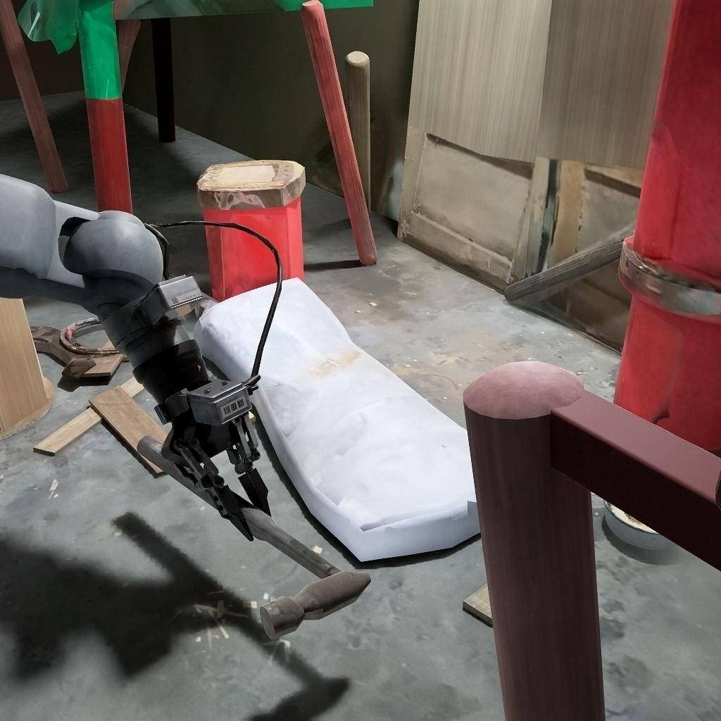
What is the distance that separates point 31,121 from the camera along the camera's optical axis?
74.28 inches

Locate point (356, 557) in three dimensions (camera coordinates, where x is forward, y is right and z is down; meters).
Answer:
(0.825, -0.004, 0.210)

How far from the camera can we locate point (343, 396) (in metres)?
0.968

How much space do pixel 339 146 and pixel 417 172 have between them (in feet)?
0.826

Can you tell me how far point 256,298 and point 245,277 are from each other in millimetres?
91

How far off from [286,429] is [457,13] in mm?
848

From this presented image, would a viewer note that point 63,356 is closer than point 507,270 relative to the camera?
Yes

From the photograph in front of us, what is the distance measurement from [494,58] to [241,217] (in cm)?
51.5

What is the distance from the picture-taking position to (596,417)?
1.126 ft

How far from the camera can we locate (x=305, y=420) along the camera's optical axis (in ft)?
3.118

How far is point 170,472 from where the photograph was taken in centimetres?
82.7

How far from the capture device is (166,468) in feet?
2.726

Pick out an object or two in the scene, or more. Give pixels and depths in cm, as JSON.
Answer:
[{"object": "hammer", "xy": [343, 588], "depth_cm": 66.4}, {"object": "wooden slat", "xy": [107, 361], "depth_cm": 116.1}, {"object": "dark leaning pole", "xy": [574, 271], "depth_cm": 122.0}]

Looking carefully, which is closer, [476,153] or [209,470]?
[209,470]

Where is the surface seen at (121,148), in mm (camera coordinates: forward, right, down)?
(1220, -378, -336)

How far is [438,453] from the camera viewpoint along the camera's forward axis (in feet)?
2.887

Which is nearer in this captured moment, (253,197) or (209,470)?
(209,470)

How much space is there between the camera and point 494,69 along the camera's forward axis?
4.310 feet
